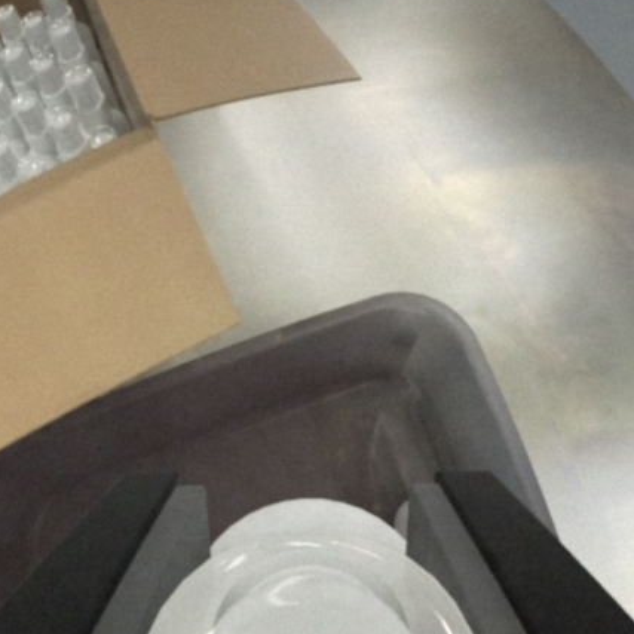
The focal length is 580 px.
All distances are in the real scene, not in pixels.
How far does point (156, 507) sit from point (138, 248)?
0.212 m

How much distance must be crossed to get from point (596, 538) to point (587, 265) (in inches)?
9.41

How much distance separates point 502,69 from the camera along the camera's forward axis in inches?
23.08

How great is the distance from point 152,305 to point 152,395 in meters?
0.113

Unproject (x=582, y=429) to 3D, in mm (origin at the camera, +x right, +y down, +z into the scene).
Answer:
(211, 80, 418)

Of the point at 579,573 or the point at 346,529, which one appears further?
the point at 346,529

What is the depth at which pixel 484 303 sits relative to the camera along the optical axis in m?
0.460

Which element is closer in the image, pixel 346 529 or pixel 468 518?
pixel 468 518

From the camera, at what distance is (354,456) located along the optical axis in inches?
15.84

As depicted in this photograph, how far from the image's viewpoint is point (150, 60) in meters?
0.295

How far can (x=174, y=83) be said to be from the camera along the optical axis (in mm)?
287

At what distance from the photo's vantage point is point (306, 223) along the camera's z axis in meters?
0.488

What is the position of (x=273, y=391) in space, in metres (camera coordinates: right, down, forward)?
(-0.029, 0.051, 0.391)

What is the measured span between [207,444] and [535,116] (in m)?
0.458

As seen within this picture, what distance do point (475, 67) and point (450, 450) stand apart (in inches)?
16.78

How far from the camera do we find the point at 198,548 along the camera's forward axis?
5.2 centimetres

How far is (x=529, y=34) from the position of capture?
0.620 m

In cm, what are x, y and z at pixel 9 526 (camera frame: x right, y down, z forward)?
(-22.3, 13.7, 35.2)

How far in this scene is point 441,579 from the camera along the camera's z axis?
0.042 m

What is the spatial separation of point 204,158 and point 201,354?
0.642 ft
